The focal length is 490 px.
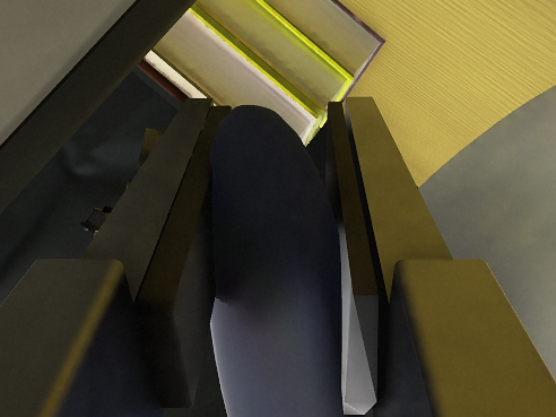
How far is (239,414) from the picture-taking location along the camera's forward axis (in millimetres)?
63

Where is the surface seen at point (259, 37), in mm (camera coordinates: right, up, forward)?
(-14, 127, 358)

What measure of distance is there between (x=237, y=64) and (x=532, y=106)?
297 mm

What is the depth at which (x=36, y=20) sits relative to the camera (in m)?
0.097

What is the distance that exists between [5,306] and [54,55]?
0.088 metres

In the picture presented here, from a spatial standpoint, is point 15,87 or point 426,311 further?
point 15,87

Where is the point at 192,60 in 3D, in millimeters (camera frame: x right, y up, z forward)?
(-63, 109, 357)

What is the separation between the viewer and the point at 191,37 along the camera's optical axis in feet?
1.173

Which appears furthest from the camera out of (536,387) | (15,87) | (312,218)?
(15,87)

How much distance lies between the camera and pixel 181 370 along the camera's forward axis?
0.044 m

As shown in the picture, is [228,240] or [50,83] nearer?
[228,240]

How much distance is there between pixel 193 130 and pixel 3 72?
2.27 inches

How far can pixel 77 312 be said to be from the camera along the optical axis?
32 mm

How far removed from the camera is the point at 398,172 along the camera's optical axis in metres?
0.055

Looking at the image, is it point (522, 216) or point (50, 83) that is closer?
point (522, 216)

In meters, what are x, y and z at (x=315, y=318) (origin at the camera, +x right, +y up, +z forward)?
(0.004, -0.011, 0.048)

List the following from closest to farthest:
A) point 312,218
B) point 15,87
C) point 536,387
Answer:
point 536,387
point 312,218
point 15,87

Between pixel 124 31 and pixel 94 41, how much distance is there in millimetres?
10

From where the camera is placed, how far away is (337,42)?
1.179 ft

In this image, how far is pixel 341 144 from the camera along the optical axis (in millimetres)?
60

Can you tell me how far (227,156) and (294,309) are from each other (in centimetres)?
1.8

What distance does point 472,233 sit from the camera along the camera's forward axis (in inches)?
2.70
